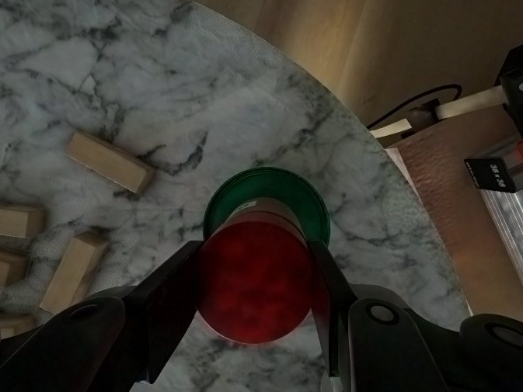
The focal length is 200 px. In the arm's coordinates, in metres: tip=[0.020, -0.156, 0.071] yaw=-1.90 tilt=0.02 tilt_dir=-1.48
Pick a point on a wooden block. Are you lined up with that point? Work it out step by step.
Wooden block: at (76, 271)
Spot straight below the gripper: (262, 233)
Gap right in the image ≈ -0.178 m
Gap up in the image ≈ -0.060 m
Image right, in the arm's axes = (cos(yaw), sin(yaw)) = (cos(-1.90), sin(-1.90)) = (-0.323, -0.946)
Image up, in the arm's axes = (-sin(yaw), cos(yaw)) = (0.946, -0.323)
Move = gap right × image right + gap up × image up = -0.178 × (-0.323, -0.946) + (-0.060) × (0.946, -0.323) = (0.001, 0.188) m
Target = tip + move = (0.020, -0.156) + (0.001, 0.188) = (0.021, 0.032) m
Length of the move = √(0.001² + 0.188²) = 0.188 m
Lined up (within 0.02 m)? 0.188 ≥ 0.02, so no
